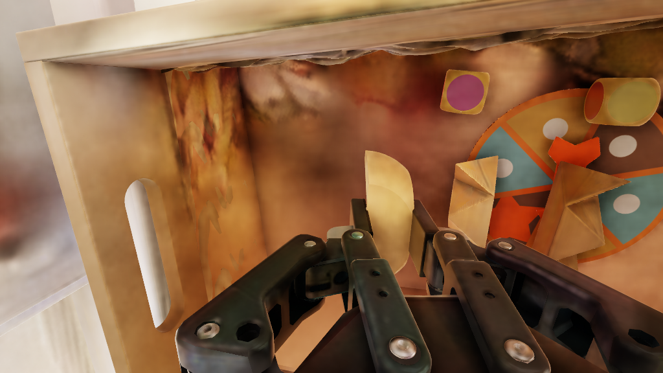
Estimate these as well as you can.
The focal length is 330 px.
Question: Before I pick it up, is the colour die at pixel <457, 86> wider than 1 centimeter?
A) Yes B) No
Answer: A

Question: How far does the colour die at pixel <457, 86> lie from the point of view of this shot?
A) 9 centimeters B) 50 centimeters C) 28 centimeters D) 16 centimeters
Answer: D

